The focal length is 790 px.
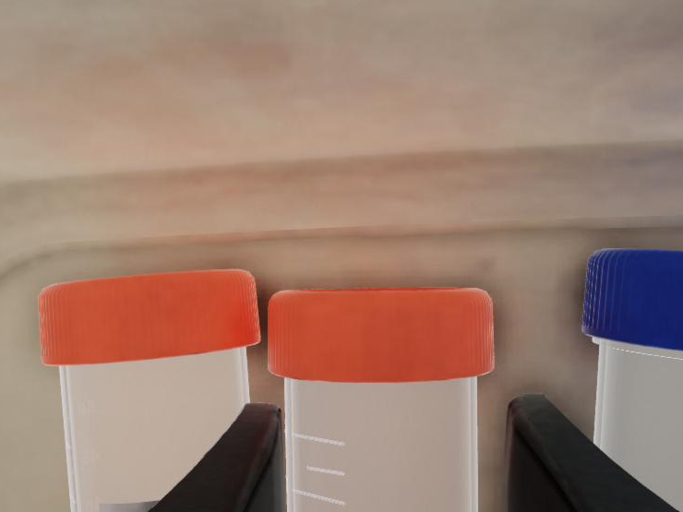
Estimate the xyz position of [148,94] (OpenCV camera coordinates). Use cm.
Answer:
(-2.5, -2.1, 10.2)

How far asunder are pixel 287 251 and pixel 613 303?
0.061m

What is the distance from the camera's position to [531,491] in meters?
0.101

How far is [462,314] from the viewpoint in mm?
110

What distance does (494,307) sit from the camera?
0.138m

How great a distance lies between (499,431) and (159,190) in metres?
0.075

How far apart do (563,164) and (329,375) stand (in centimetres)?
5.6

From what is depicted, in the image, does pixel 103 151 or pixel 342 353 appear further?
pixel 103 151

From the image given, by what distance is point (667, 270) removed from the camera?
0.333 feet

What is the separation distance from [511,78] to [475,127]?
2.1 centimetres

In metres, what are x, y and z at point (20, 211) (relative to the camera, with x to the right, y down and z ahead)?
(-0.061, -0.008, 0.151)

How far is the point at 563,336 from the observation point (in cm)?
13.6

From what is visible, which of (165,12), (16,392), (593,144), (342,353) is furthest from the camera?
(16,392)

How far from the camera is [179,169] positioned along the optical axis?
14.1 centimetres

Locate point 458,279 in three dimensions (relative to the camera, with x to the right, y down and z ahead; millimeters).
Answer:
(21, 4, 139)

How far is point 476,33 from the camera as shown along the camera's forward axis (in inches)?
3.30

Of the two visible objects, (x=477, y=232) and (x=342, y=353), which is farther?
(x=477, y=232)

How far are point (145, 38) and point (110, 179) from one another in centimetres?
6.5

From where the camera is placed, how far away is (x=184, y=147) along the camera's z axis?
0.416 feet

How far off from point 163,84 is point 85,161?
4.2 cm

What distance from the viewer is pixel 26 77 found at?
0.310 ft

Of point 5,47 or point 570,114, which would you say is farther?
point 570,114

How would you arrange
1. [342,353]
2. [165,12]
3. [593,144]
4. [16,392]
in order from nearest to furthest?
[165,12] → [342,353] → [593,144] → [16,392]
